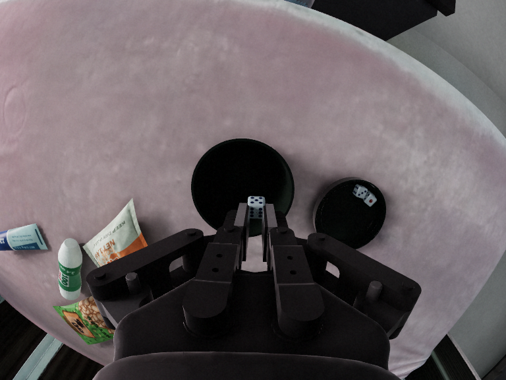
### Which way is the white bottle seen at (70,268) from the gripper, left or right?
Left

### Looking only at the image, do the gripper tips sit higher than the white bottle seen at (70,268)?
Yes

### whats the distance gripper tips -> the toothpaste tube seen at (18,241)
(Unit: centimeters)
42.4cm

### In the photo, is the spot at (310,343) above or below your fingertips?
Below

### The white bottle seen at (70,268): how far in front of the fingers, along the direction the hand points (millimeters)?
59mm

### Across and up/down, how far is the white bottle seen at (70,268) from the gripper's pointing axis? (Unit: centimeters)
Left by 25.4cm; down by 11.3cm

